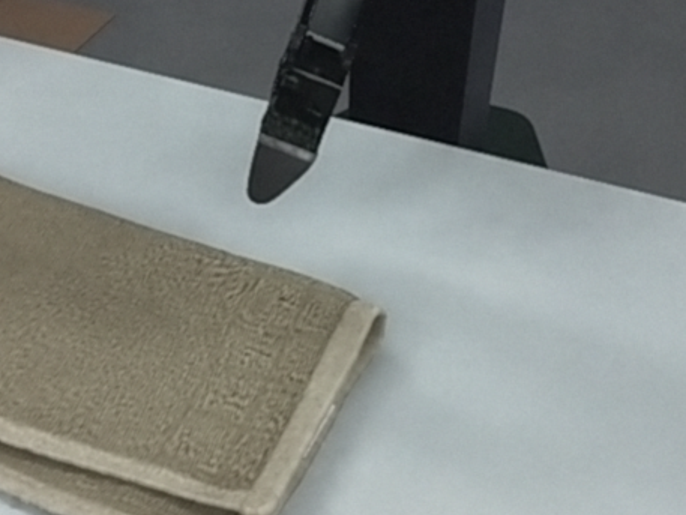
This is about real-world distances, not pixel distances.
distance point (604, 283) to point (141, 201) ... 11 inches.
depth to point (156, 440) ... 16 inches.
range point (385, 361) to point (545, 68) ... 70 inches.
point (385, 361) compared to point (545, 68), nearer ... Point (385, 361).
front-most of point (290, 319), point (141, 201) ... Point (290, 319).
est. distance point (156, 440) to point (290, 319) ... 3 inches.
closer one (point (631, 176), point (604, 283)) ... Point (604, 283).
